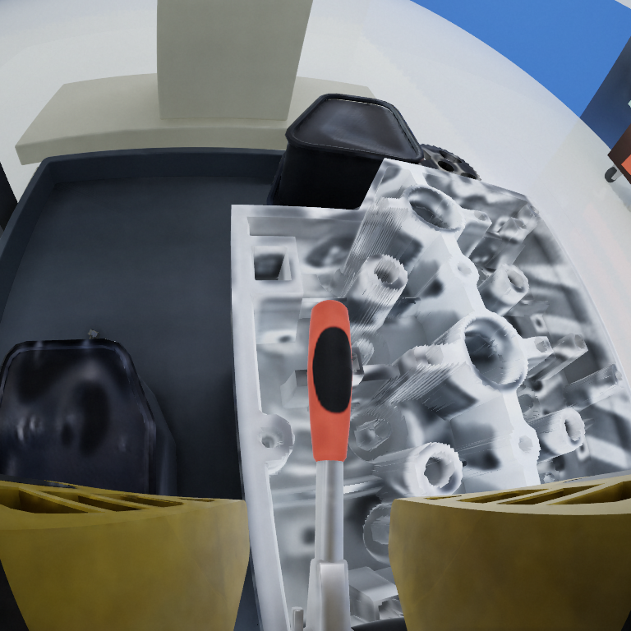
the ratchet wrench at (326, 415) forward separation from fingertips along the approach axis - 1.4in
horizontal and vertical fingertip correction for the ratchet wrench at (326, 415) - right 0.1in, up 0.7in
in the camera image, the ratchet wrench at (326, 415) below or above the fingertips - above
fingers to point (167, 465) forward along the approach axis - 6.3in
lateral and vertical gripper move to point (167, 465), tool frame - left 4.0in, down 1.9in
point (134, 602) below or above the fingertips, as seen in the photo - below
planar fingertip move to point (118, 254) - left 8.3in, up 5.2in
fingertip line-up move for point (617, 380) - right 7.1in, up 0.5in
